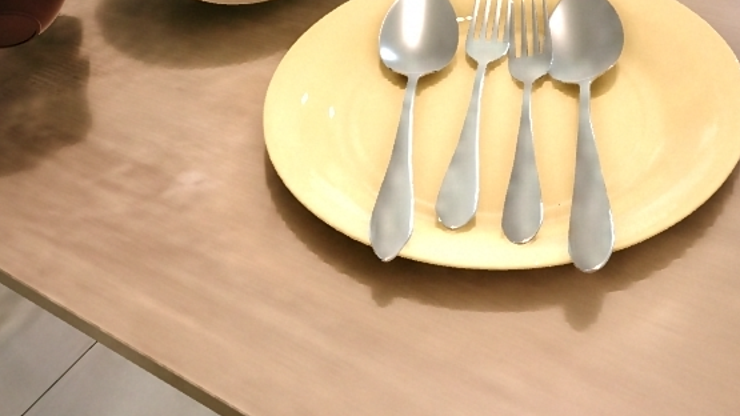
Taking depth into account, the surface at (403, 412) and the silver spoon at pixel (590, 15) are 24 centimetres apart.
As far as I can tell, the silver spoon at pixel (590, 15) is 43 centimetres from the camera.
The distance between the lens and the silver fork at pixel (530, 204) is 34 centimetres.
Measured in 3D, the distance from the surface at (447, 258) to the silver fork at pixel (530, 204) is 5 centimetres.
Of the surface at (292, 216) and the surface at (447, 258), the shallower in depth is the surface at (447, 258).
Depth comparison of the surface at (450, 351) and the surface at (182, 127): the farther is the surface at (182, 127).
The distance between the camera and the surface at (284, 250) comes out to 36 centimetres.
